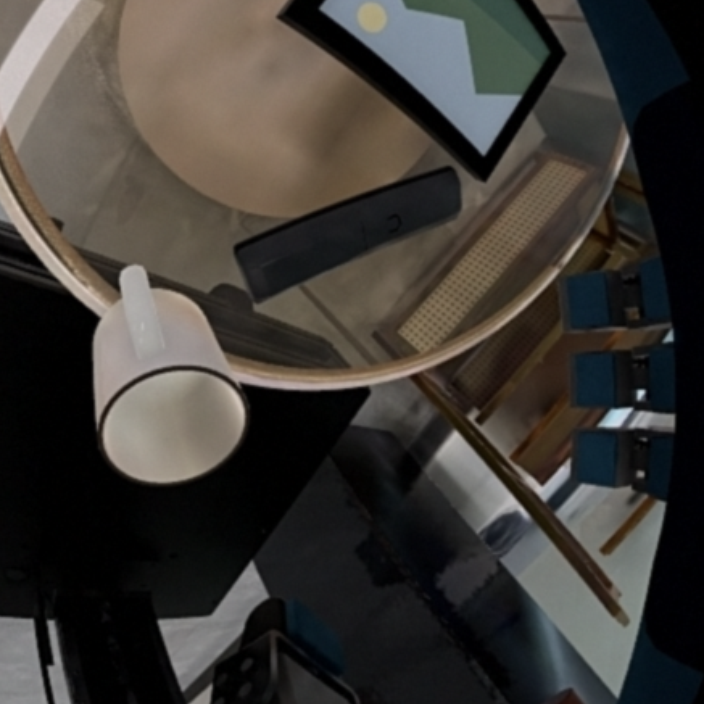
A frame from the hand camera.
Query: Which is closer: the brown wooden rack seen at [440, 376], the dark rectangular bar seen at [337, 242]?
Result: The dark rectangular bar.
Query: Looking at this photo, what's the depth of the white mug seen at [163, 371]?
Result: Approx. 6.9 inches.
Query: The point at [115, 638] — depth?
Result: Approx. 15.4 inches.
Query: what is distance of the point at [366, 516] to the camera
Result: Approx. 31.6 inches.
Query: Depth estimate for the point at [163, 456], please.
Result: Approx. 8.8 inches.
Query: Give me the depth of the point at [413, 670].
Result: Approx. 24.1 inches.
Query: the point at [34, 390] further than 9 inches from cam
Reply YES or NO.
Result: YES.
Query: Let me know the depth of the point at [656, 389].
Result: Approx. 5.1 inches.
